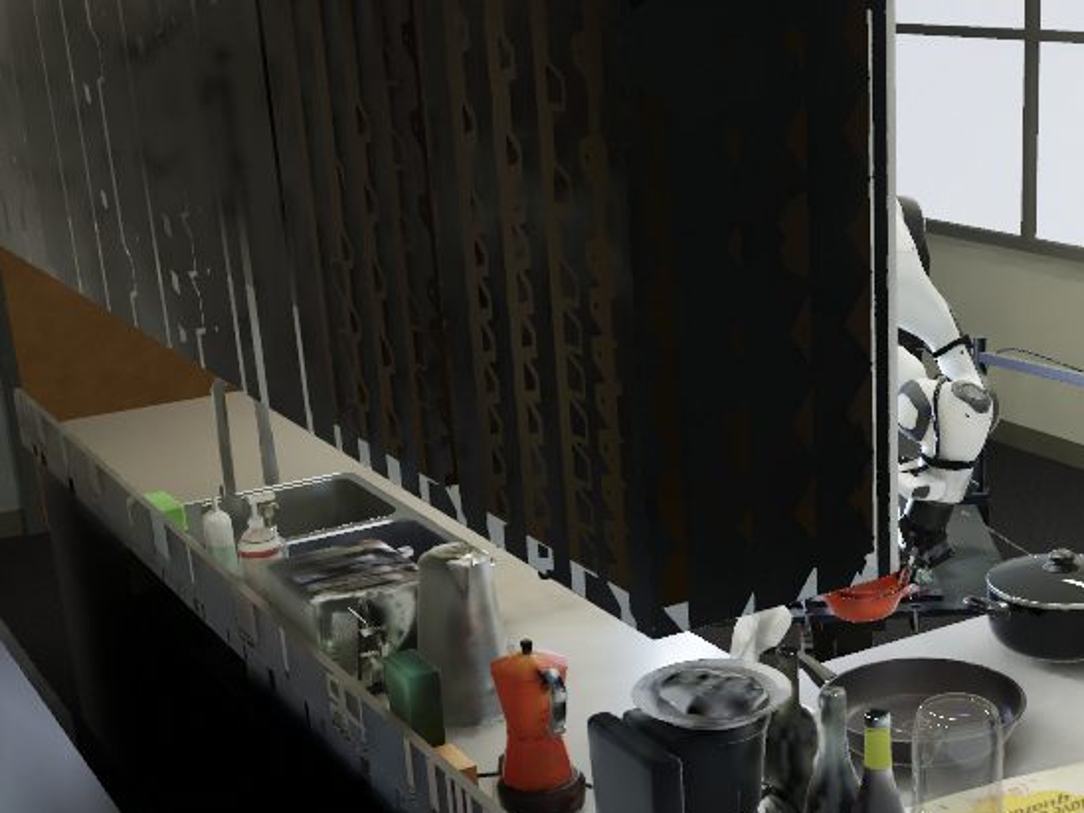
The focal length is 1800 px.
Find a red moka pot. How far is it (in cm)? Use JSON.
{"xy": [525, 762], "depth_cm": 250.5}
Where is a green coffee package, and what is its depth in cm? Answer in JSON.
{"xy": [422, 717], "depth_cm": 258.8}
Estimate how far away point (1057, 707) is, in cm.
281.2
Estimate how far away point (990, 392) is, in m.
2.904
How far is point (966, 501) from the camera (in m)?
3.831
